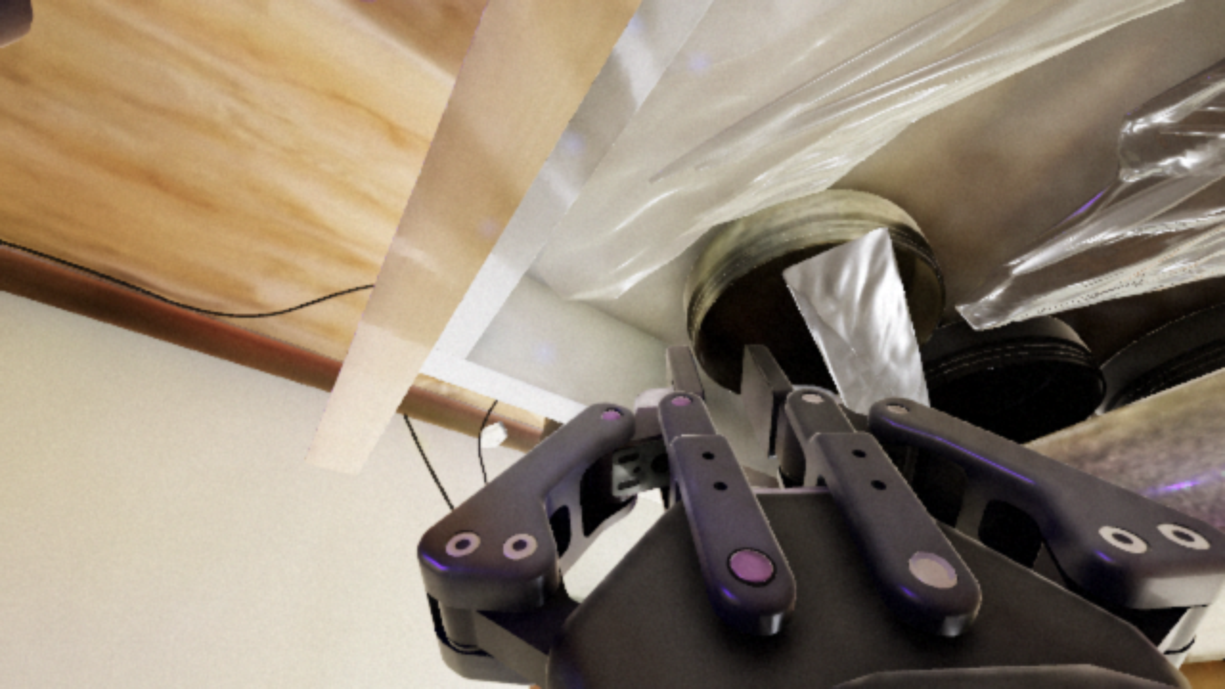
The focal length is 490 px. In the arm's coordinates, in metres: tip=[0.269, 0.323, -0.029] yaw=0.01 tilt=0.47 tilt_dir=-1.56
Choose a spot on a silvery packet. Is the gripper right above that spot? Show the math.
Silvery packet: pixel (852, 284)
Spot straight below the gripper: (704, 309)
Error right in the image ~ 0.051 m
Error up in the image ~ 0.014 m
Image right, in the arm's axes = (cos(yaw), sin(yaw)) = (cos(0.01), sin(0.01)) = (1.000, 0.010)
Image up, in the arm's axes = (-sin(yaw), cos(yaw)) = (-0.010, 1.000)
Move = error right * image right + error up * image up = 0.051 * (1.000, 0.010) + 0.014 * (-0.010, 1.000) = (0.051, 0.015) m
Target = tip + move = (0.269, 0.323) + (0.051, 0.015) = (0.320, 0.338) m
Distance to move = sqrt(0.051**2 + 0.015**2) = 0.053 m
Lined up (within 0.02 m)? 0.053 >= 0.02, so no
